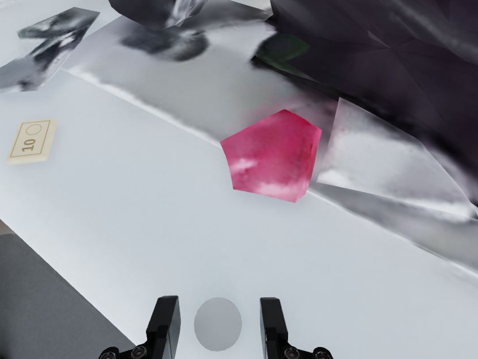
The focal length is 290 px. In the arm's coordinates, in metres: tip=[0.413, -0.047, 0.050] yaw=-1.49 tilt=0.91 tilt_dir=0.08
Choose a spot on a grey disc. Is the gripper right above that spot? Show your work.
Grey disc: pixel (217, 328)
Where the gripper would land: (220, 317)
Error right in the picture ~ -0.001 m
Error up in the picture ~ -0.005 m
Picture right, in the arm's axes = (cos(yaw), sin(yaw)) = (cos(-1.49), sin(-1.49)) = (0.081, -0.997)
Picture up, in the arm's axes = (-sin(yaw), cos(yaw)) = (0.997, 0.081)
Move = error right * picture right + error up * picture up = -0.001 * (0.081, -0.997) + (-0.005) * (0.997, 0.081) = (-0.005, 0.001) m
Target = tip + move = (0.413, -0.047) + (-0.005, 0.001) = (0.408, -0.046) m
Length of the move = sqrt((-0.005)**2 + 0.001**2) = 0.005 m
Lined up (within 0.02 m)? 0.005 < 0.02, so yes
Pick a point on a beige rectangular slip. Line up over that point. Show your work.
Beige rectangular slip: pixel (28, 140)
Where the gripper would land: (220, 317)
Error right in the picture ~ -0.136 m
Error up in the picture ~ 0.109 m
Picture right, in the arm's axes = (cos(yaw), sin(yaw)) = (cos(-1.49), sin(-1.49)) = (0.081, -0.997)
Picture up, in the arm's axes = (-sin(yaw), cos(yaw)) = (0.997, 0.081)
Move = error right * picture right + error up * picture up = -0.136 * (0.081, -0.997) + 0.109 * (0.997, 0.081) = (0.098, 0.144) m
Target = tip + move = (0.413, -0.047) + (0.098, 0.144) = (0.511, 0.097) m
Length of the move = sqrt(0.098**2 + 0.144**2) = 0.174 m
Lined up to begin with (within 0.02 m)? 0.174 >= 0.02, so no
